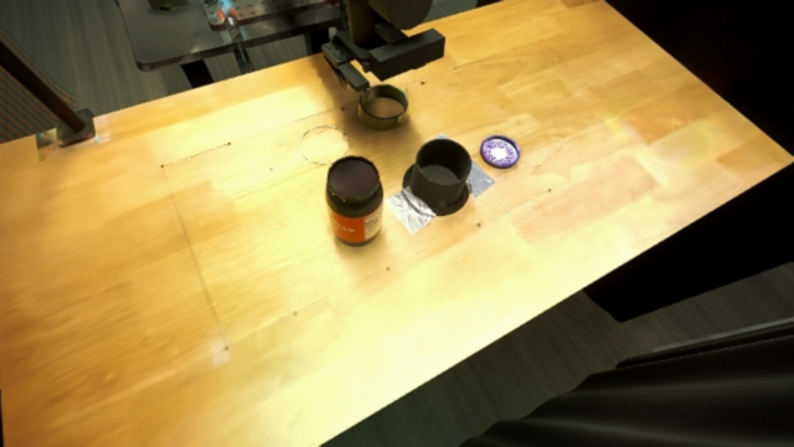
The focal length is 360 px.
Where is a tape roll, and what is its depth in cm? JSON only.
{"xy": [390, 123], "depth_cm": 60.3}
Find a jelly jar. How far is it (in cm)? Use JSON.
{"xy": [354, 194], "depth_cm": 41.1}
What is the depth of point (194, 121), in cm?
60.0
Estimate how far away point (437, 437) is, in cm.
116.1
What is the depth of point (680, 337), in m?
1.363
